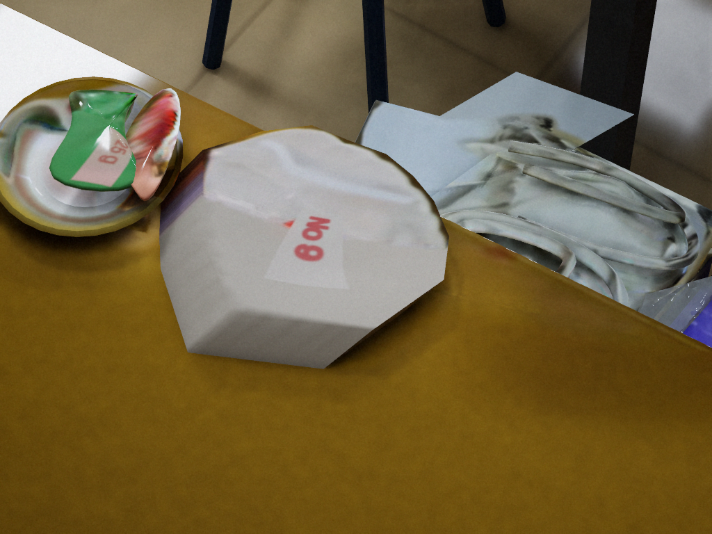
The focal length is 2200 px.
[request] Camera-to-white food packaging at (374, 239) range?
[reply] 171 cm.
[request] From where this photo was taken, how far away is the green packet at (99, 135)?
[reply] 174 cm.
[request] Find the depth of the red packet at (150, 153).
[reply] 173 cm.
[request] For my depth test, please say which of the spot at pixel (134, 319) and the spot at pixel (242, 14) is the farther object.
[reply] The spot at pixel (242, 14).
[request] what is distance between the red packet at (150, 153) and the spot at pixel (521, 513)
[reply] 41 cm.
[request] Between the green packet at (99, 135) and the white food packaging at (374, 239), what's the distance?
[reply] 23 cm.
